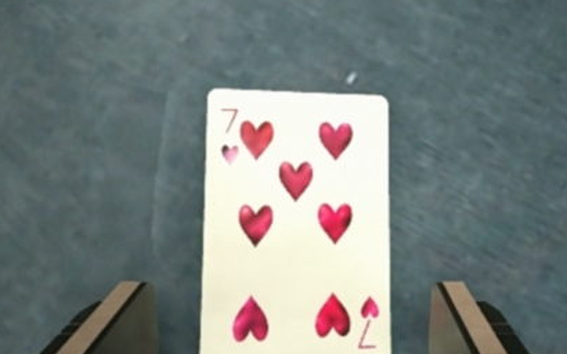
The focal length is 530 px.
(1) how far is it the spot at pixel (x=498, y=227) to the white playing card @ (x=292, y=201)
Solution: 6.4 centimeters
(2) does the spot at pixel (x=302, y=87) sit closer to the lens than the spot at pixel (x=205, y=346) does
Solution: no
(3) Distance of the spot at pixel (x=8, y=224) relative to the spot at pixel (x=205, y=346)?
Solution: 7.3 centimeters
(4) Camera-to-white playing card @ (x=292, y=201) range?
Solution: 16.4 centimeters
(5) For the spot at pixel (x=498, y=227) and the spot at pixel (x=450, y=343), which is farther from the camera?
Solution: the spot at pixel (x=498, y=227)
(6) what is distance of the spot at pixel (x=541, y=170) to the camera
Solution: 16.2 centimeters
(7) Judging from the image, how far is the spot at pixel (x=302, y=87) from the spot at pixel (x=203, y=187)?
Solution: 4.6 centimeters
